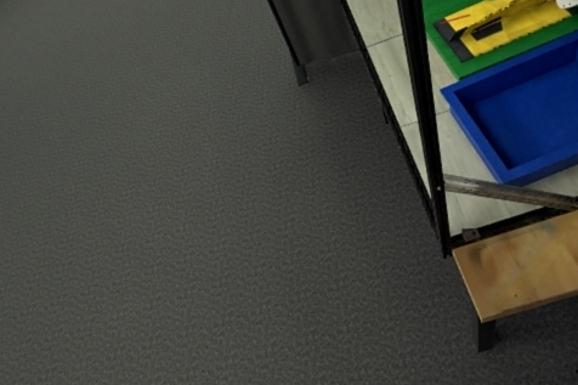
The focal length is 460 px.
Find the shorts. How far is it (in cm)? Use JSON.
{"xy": [519, 20], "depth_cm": 109.3}
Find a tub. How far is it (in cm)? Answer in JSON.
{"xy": [553, 129], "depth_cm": 98.8}
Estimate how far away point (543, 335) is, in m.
1.473
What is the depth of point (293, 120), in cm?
230.8
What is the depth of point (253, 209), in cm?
207.4
